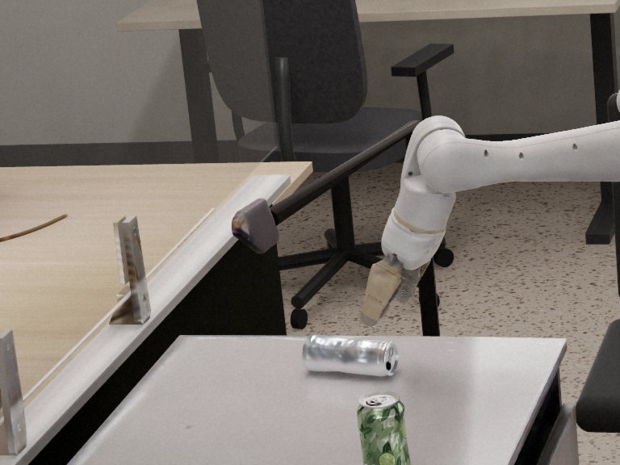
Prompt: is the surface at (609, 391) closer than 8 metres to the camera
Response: Yep

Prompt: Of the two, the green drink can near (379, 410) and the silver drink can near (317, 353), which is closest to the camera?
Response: The green drink can

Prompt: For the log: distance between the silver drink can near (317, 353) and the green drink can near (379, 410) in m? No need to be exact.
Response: 0.5 metres

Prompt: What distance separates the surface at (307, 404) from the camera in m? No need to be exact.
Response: 3.2 metres

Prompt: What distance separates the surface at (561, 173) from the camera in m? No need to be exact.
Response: 3.1 metres

